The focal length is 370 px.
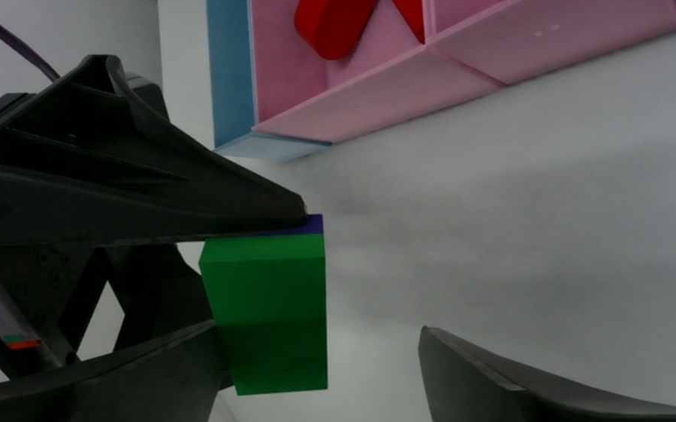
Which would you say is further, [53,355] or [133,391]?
[53,355]

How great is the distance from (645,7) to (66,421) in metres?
0.20

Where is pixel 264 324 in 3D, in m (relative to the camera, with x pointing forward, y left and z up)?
(0.109, 0.021, -0.033)

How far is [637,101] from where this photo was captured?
0.17 metres

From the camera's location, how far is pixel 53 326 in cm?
11.8

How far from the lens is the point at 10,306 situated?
0.336 ft

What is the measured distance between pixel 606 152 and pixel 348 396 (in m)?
0.26

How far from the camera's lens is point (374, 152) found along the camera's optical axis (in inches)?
11.27

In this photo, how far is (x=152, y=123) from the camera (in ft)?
0.43

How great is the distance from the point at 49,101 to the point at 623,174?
22.8 cm

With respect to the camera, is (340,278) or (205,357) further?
(340,278)

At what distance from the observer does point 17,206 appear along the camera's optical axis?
86 millimetres

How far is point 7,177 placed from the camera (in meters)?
0.08

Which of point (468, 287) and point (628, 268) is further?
point (468, 287)

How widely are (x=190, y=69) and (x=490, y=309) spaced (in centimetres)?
52.7

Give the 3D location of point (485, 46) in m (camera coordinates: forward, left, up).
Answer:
(0.163, -0.064, 0.071)

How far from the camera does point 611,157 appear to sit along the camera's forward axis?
0.17 metres
